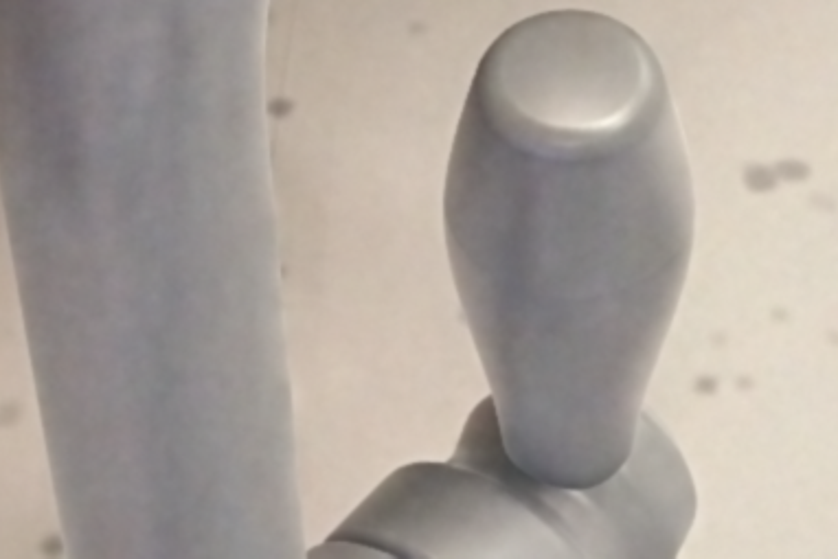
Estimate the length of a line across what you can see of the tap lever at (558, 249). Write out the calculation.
Actual span: about 2.1 cm
Endpoints: (448, 249), (693, 249)
Span in pixels = 693 - 448 = 245 px
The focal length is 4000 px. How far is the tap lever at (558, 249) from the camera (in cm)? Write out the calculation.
Depth = focal length * actual span / span in pixels = 4000 * 2.1 / 245 = 34.3 cm
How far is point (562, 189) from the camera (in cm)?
33.1
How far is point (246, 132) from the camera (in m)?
0.27
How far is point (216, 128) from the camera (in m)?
0.26
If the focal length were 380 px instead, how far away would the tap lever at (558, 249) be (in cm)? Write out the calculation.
Depth = focal length * actual span / span in pixels = 380 * 2.1 / 245 = 3.3 cm
